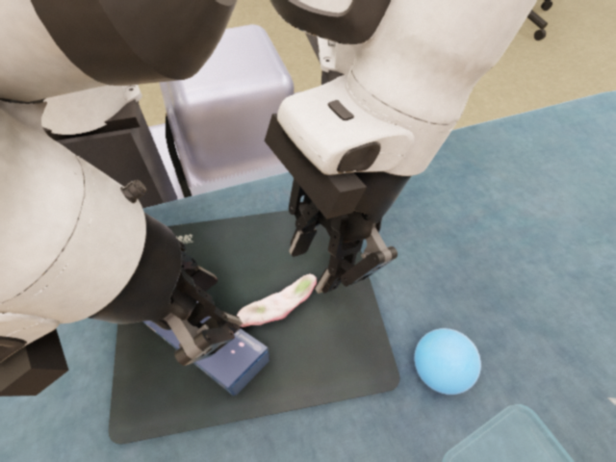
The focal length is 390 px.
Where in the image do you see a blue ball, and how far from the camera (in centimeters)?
[460, 371], 36.0 centimeters

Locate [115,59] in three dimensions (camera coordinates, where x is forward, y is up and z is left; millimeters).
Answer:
(143, 63, 71)

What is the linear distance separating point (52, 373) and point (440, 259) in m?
0.42

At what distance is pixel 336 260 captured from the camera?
1.218 feet

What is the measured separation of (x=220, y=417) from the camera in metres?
0.38

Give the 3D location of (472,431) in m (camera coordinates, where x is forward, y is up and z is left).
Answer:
(0.383, -0.199, -0.163)

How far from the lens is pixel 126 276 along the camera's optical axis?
20.9 centimetres

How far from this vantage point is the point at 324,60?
695 mm

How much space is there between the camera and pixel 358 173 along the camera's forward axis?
0.975ft

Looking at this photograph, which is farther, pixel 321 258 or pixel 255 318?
pixel 321 258

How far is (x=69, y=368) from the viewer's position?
16.10 inches

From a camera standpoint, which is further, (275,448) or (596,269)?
(596,269)

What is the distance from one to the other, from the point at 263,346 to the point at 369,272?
0.430 ft

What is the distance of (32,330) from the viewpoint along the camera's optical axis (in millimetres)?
201

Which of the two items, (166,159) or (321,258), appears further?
(166,159)

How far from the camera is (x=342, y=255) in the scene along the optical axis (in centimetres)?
36.8

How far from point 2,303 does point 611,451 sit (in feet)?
1.67

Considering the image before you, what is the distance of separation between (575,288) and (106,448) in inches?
21.54
